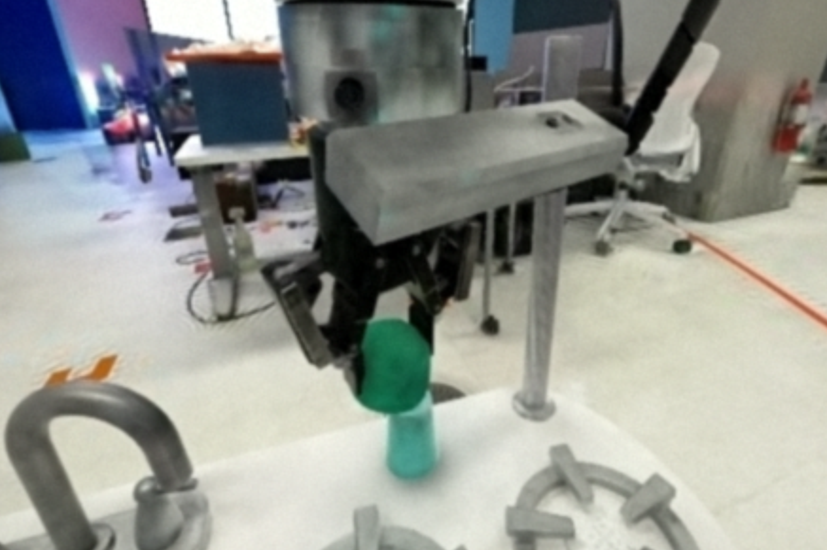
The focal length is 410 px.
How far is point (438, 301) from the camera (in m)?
0.281
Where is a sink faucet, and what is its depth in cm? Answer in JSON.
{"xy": [67, 530], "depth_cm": 26.9}
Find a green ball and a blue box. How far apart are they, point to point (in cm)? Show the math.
Green ball: at (392, 380), depth ~ 26.0 cm
Blue box: at (229, 110), depth ~ 129.3 cm
Difference across the image ~ 77.8 cm
Depth difference = 129.3 - 26.0 = 103.3 cm
Straight-line distance = sqrt(difference across the image**2 + depth difference**2) = sqrt(77.8**2 + 103.3**2) = 129.3 cm
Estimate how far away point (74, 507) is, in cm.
27.2
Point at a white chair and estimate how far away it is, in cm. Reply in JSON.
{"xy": [665, 133], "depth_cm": 184.3}
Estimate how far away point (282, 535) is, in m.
0.315
